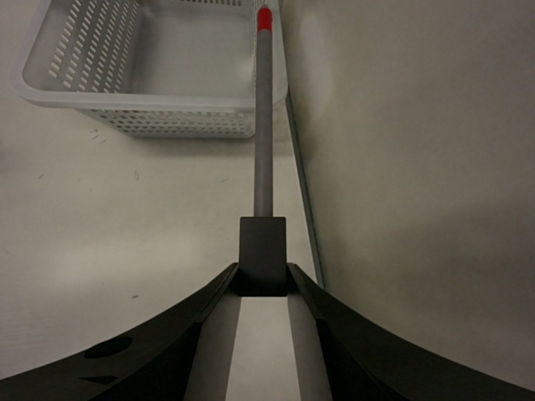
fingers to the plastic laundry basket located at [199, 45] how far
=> About 417 mm.
